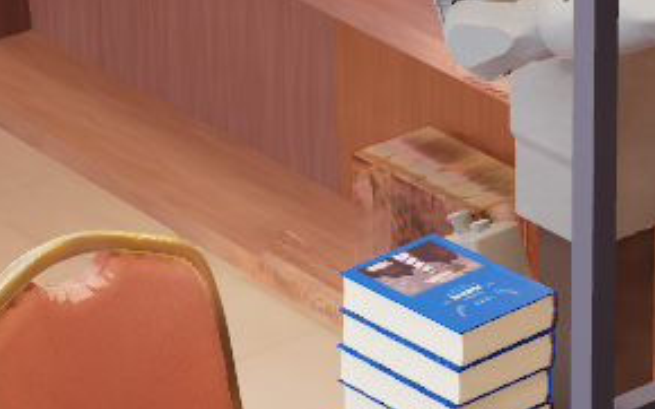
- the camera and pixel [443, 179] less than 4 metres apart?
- no
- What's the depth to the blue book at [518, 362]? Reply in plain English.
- Maybe 4.38 metres.
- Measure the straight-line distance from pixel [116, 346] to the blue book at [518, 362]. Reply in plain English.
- roughly 0.58 metres
